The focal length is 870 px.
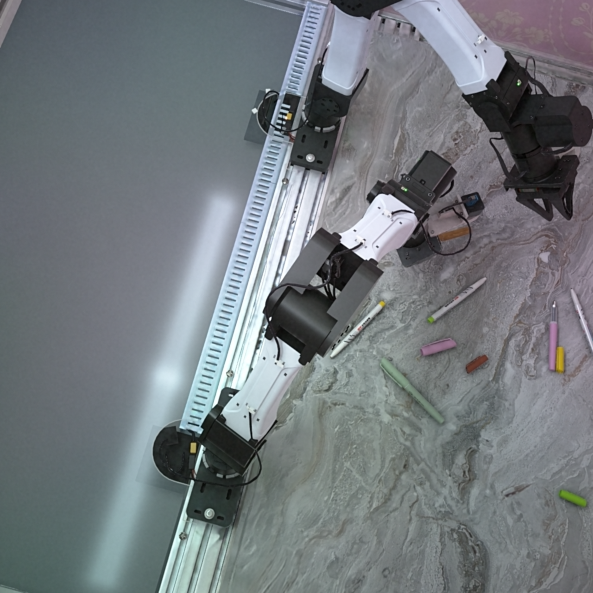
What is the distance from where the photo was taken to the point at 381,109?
1552 millimetres

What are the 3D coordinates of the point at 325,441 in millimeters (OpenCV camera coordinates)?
(45, 226, 1346)

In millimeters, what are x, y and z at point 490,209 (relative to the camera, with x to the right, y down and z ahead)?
(337, -151, 1506)

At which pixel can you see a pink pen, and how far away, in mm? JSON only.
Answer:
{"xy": [551, 331], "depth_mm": 1430}

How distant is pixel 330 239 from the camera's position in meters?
0.991

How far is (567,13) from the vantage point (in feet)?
5.152

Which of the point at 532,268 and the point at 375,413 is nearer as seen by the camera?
the point at 375,413

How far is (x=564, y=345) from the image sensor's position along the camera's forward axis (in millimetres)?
1435

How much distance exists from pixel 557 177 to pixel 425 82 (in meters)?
0.401

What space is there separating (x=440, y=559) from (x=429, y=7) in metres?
0.793

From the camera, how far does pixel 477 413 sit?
1.383 m

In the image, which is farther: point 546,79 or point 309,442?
point 546,79

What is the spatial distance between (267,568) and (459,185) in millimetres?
722

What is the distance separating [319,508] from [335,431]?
12.2 cm

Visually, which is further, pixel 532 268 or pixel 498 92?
pixel 532 268

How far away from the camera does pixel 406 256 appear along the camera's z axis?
133.3 cm

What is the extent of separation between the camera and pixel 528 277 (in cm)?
147.0

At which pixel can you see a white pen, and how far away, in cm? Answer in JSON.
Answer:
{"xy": [450, 304], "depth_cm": 142.9}

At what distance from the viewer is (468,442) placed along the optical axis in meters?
1.366
